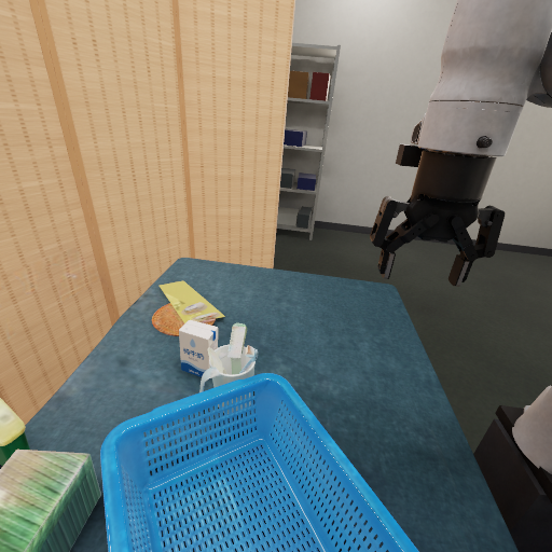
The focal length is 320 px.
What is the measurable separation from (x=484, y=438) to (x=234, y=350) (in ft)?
1.769

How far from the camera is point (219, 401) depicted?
18.80 inches

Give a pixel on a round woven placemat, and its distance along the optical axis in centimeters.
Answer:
[165, 322], 78.5 centimeters

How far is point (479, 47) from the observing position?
28.4 cm

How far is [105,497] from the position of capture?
339mm

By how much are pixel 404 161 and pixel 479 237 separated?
0.446 ft

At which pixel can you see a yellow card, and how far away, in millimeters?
[197, 305], 837 millimeters

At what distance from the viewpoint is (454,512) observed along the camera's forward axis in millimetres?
459

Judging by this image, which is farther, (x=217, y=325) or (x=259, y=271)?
(x=259, y=271)

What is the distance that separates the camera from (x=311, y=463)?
43.9 centimetres

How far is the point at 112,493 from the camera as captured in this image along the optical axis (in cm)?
34.4

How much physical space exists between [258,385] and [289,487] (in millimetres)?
151

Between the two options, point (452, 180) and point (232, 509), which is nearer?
point (452, 180)

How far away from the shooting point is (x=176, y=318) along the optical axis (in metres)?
0.805

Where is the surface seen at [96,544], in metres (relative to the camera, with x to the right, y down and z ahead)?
(-0.221, 0.331, 0.389)

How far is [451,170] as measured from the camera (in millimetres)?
332

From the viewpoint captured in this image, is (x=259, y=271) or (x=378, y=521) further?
(x=259, y=271)

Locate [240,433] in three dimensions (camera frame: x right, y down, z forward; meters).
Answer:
(-0.057, 0.257, 0.515)

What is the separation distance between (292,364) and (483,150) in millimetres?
533

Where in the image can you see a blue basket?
(126, 478)
